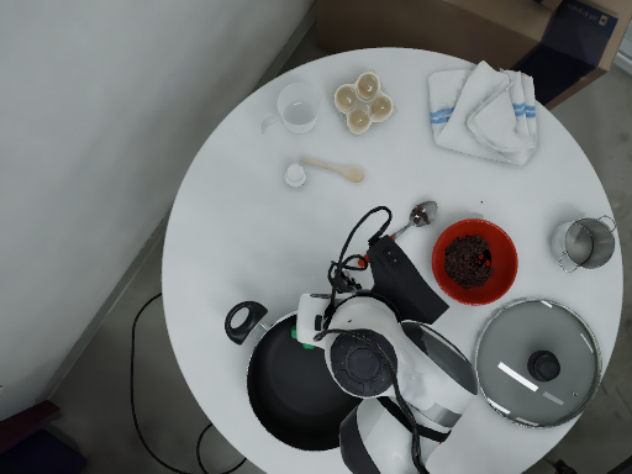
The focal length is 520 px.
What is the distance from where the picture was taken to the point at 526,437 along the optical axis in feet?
3.322

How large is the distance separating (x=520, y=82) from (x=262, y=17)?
71.0cm

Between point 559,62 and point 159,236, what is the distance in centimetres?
129.8

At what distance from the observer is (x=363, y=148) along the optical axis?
3.421ft

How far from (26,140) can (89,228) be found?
43.5 centimetres

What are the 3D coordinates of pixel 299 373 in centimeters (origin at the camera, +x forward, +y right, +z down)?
(100.9, -3.2, 26.3)

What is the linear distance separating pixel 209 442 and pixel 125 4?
4.561ft

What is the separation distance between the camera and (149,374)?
1.750 m

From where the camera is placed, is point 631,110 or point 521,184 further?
point 631,110

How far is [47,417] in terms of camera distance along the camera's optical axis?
5.408ft

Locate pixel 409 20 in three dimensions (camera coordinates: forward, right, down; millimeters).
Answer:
(1422, 253, -589)

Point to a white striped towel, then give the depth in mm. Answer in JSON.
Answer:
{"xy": [493, 132], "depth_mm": 1019}

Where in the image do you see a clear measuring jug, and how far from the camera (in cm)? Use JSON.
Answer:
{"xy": [303, 103], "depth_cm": 104.4}

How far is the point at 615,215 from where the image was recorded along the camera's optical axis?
5.934 feet

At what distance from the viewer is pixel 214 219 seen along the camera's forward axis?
1029 millimetres

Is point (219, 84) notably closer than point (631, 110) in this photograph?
Yes

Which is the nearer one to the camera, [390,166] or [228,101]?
[390,166]

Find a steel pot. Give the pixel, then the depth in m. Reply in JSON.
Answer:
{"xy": [590, 243], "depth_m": 1.037}

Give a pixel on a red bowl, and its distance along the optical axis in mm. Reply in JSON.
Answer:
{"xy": [500, 253], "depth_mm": 1009}

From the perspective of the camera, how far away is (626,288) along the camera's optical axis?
1793mm

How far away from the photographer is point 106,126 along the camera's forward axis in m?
1.012
